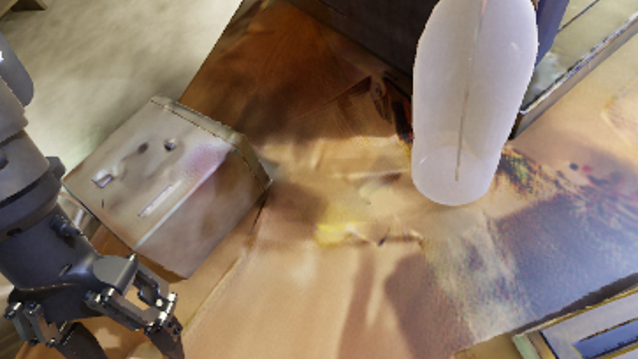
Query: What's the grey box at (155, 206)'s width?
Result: 168 mm
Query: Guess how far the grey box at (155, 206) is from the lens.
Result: 320 mm
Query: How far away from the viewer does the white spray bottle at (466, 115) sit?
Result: 241 mm
